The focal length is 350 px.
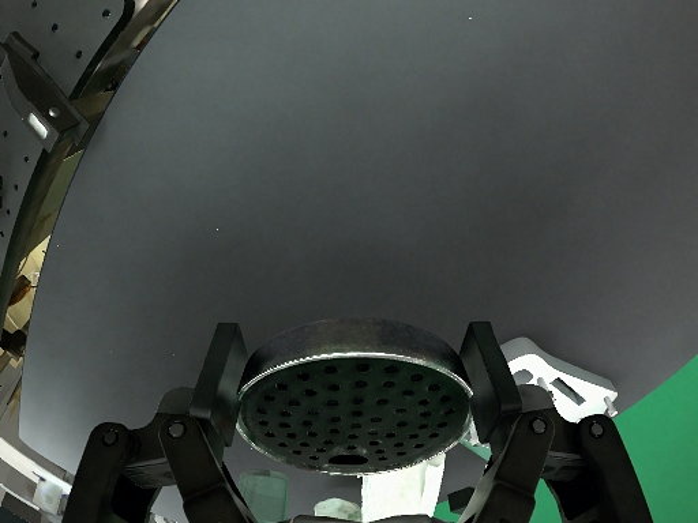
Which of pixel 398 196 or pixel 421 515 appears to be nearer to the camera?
pixel 421 515

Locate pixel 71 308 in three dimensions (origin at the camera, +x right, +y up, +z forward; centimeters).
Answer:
(-25.4, -4.3, 24.7)

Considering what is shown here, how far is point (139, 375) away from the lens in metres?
0.29

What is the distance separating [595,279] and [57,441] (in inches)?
33.43

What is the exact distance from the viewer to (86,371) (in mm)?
298

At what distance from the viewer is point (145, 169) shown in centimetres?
18.5

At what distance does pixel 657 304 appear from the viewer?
265mm

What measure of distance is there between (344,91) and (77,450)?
72.3 cm

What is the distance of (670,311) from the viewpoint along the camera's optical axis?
273mm

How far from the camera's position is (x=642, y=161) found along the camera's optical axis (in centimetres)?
18.4

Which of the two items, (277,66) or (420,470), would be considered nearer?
(277,66)

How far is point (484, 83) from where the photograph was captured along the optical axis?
6.46 inches

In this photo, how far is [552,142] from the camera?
0.18 metres

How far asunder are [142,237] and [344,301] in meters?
0.15

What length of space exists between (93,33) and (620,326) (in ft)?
1.60

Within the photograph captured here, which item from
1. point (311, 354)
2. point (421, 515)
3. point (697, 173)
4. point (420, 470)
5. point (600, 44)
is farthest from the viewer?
point (420, 470)

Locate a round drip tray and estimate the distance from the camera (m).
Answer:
(372, 333), 0.099 m

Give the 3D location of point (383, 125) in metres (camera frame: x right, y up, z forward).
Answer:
(0.019, 0.073, 0.178)
